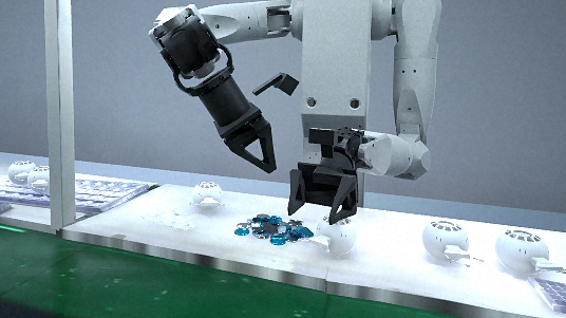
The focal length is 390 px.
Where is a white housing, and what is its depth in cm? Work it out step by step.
Location: (531, 247)
Endpoints: (529, 274), (541, 239)
Apparent span = √((541 - 529)² + (274 - 239)²) = 37 px
True span ≈ 5.2 cm
Depth = focal length × true span / apparent span = 390 × 5.2 / 37 = 54.8 cm
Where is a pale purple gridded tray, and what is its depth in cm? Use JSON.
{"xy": [95, 190], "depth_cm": 92.1}
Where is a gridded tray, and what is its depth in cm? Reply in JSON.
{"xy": [564, 292], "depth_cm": 49.6}
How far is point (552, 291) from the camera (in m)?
0.498
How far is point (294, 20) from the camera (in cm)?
118.1
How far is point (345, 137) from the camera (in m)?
0.714
